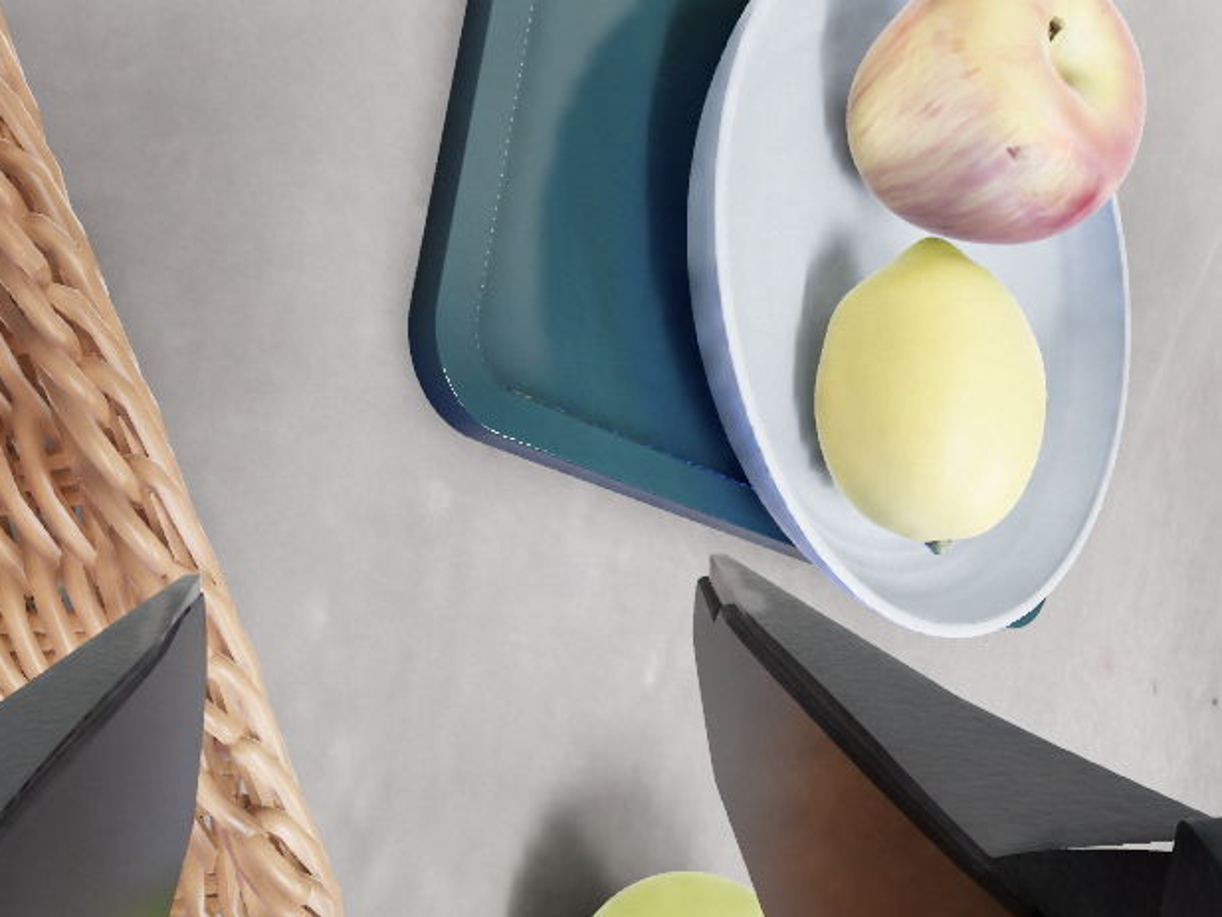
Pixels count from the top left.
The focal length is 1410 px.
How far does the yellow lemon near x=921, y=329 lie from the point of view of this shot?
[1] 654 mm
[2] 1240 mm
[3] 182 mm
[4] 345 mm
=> 4
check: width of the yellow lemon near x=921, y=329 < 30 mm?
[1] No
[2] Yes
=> 1
